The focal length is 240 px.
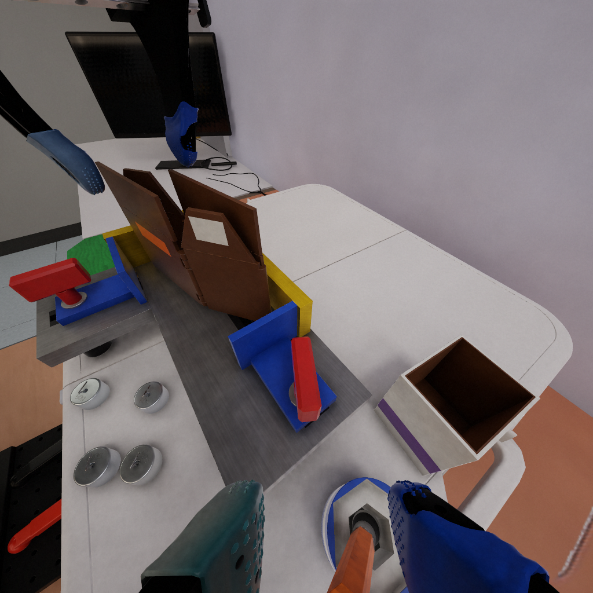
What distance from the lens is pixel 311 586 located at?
0.485ft

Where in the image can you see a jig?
(293, 391)

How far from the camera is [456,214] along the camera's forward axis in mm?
473

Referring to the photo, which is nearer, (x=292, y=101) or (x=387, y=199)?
(x=387, y=199)

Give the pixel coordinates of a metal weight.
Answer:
(98, 394)

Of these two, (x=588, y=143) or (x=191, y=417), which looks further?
(x=588, y=143)

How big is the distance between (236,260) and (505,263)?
0.51 meters

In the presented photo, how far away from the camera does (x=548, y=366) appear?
0.25 meters

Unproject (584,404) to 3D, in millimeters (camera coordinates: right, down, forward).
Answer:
(515, 193, 423)

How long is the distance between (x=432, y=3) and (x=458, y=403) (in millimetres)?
588

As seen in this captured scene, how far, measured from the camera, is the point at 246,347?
16.4 centimetres

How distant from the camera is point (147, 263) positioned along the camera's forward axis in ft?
0.87

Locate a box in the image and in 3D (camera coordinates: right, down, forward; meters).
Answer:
(462,413), at (0.146, 0.102, 0.208)

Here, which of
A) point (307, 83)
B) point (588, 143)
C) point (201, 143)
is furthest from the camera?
point (201, 143)

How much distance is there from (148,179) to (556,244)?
55.2 cm

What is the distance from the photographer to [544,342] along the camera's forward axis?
0.27 meters

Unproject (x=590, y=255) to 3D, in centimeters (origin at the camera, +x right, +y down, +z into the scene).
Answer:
(42.7, -6.0, 34.4)

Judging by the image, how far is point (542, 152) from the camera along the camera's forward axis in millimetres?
341

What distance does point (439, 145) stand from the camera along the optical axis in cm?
44.8

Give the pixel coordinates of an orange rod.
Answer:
(354,580)

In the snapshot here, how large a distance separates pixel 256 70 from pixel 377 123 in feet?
1.92
